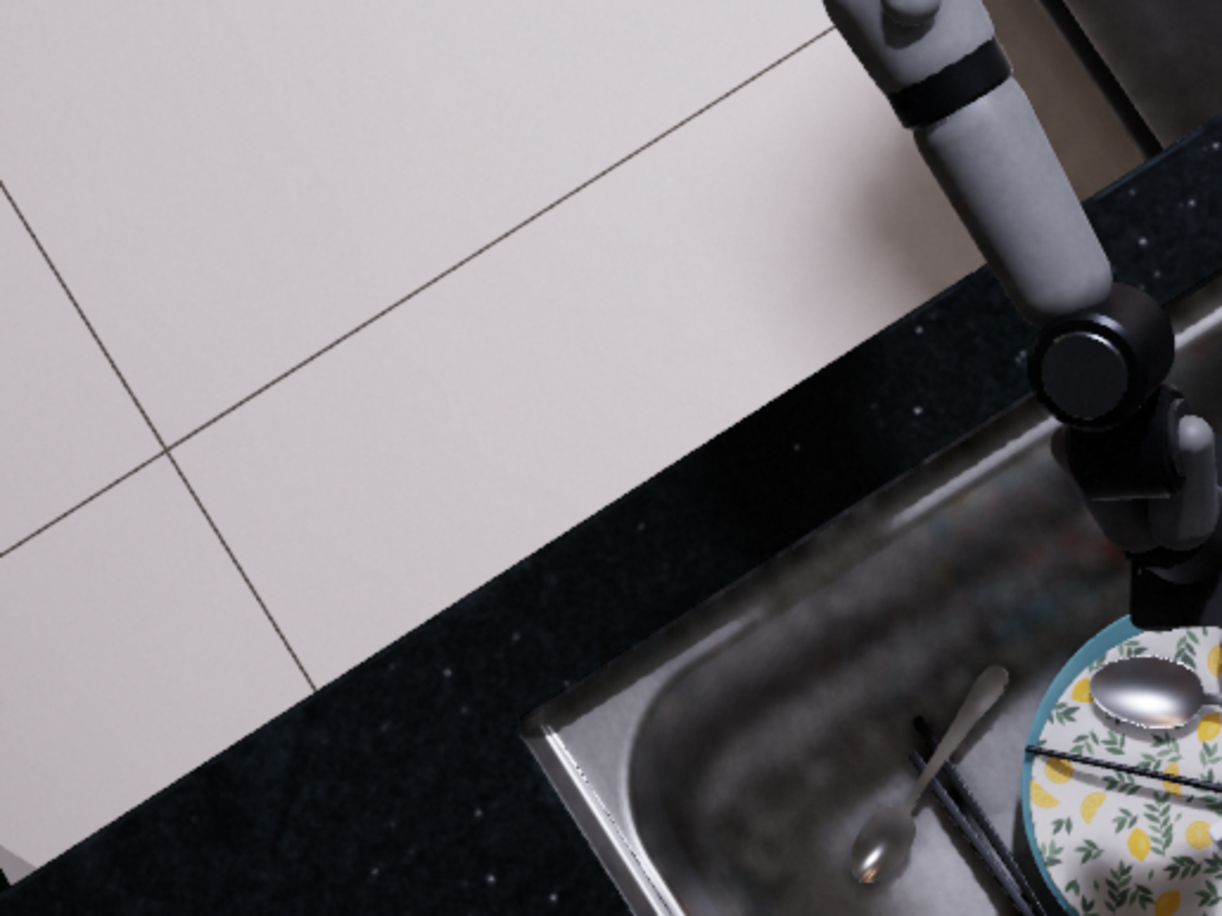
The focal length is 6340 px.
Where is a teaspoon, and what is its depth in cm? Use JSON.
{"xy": [888, 831], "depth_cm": 366.1}
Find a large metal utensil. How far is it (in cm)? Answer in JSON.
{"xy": [1125, 691], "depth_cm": 363.9}
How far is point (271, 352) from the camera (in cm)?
439.3
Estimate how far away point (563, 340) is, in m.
4.382
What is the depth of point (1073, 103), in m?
4.396
